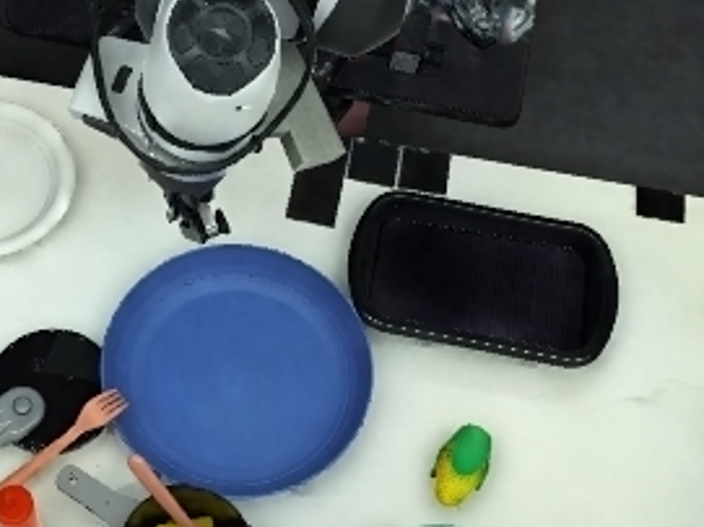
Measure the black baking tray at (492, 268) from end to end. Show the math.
Physical span ~ 26.0 cm
Endpoints: (348, 252), (618, 304)
Span in the image = sqrt((618 - 348)**2 + (304 - 252)**2) = 275 px
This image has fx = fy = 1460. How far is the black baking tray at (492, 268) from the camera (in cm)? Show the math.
Depth = focal length * physical span / span in the image = 1460 * 26.0 / 275 = 138.0 cm
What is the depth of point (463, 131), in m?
2.404
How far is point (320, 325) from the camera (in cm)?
138.9
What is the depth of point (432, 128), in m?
2.404
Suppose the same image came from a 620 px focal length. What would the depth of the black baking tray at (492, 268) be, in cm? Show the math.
Depth = focal length * physical span / span in the image = 620 * 26.0 / 275 = 58.6 cm
